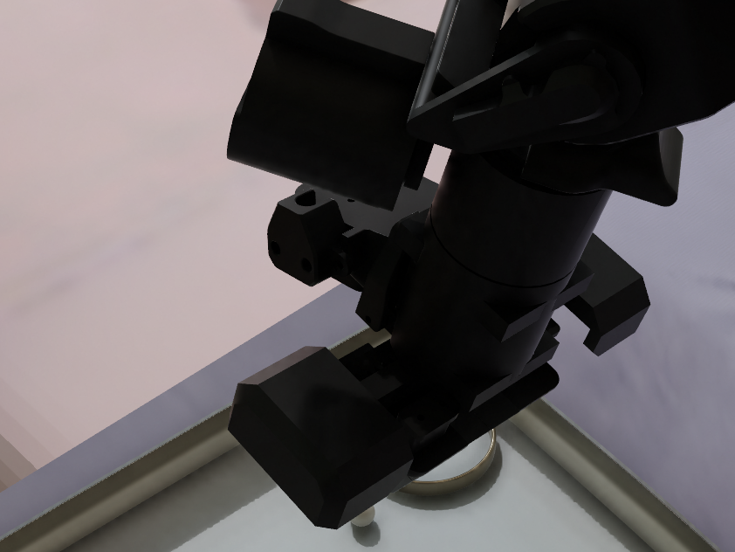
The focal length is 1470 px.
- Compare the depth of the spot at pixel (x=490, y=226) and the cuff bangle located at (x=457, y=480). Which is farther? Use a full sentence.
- Between the spot at pixel (x=490, y=226) and the cuff bangle located at (x=457, y=480), the one lying at greater depth is the cuff bangle located at (x=457, y=480).
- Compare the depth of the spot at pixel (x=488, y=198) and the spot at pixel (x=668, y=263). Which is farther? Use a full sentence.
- Between the spot at pixel (x=488, y=198) and the spot at pixel (x=668, y=263), the one lying at greater depth is the spot at pixel (x=668, y=263).
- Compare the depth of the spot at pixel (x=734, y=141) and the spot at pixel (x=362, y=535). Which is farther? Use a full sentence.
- Between the spot at pixel (x=734, y=141) and the spot at pixel (x=362, y=535), the one lying at greater depth is the spot at pixel (x=734, y=141).
